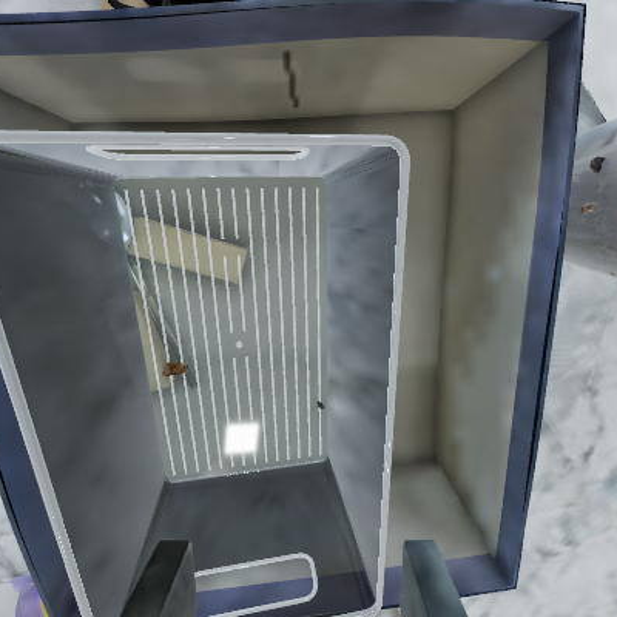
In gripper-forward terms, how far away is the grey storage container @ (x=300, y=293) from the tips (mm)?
Around 184 millimeters.

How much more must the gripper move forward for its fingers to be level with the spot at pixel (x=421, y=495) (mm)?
Around 177 millimeters.

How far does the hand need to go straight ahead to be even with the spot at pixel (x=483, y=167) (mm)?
Around 155 millimeters.

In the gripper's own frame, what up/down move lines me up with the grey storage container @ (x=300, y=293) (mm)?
40 millimeters up.

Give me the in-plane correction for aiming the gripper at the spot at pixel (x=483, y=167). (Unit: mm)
112 millimeters to the right, 124 millimeters up.

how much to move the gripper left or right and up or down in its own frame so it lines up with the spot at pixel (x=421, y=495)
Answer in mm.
96 millimeters to the right, 129 millimeters down.

